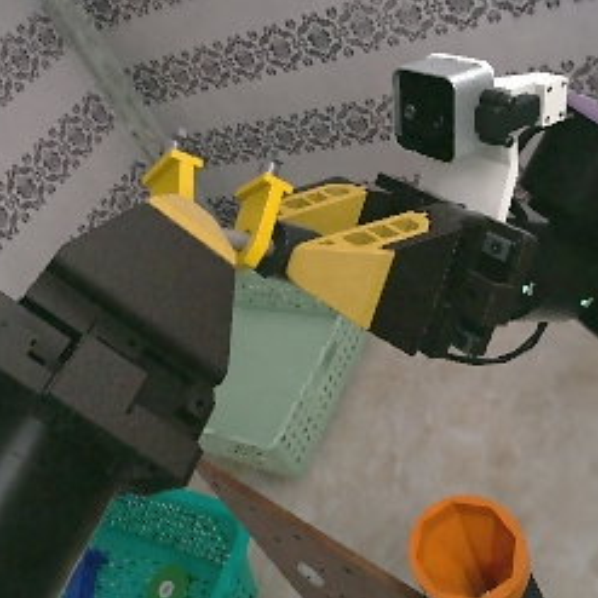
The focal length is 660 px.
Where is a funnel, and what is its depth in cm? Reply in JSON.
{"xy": [449, 553], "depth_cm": 32.9}
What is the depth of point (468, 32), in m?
0.743
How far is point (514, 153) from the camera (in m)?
0.298
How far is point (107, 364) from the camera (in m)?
0.162
